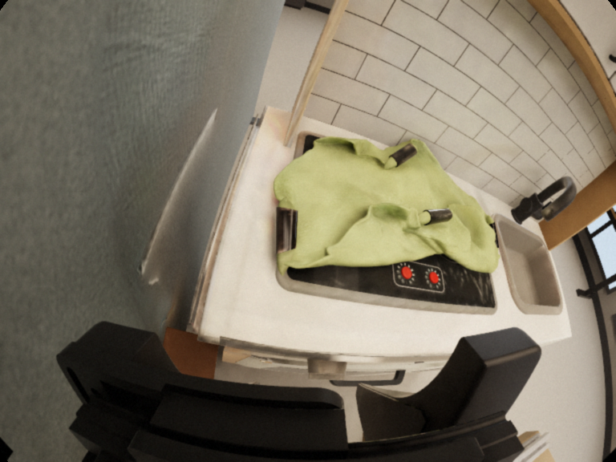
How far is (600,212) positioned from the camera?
28.8 cm

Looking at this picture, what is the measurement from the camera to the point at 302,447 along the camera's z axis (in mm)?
26

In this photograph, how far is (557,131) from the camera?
25.8 cm

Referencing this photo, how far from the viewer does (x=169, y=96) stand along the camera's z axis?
193 millimetres

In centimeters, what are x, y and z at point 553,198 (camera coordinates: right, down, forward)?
(52.2, -6.9, 37.9)

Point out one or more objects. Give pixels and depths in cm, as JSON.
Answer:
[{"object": "green cloth", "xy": [320, 227], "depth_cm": 22.7}]

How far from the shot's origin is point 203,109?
0.314m

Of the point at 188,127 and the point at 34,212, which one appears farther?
the point at 188,127

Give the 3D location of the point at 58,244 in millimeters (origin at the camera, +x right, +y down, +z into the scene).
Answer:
(-133, 7, 94)

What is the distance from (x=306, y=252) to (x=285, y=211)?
37 mm

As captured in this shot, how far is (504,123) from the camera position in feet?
0.912

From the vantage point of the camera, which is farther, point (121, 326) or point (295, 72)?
point (295, 72)

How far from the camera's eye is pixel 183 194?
0.343m

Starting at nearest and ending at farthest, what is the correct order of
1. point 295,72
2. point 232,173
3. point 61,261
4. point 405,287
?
point 61,261 → point 405,287 → point 232,173 → point 295,72

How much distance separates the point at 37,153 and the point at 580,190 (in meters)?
0.764

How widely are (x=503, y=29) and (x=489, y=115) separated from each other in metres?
0.128

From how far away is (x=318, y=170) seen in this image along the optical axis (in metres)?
0.258

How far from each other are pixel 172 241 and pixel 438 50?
0.422 m
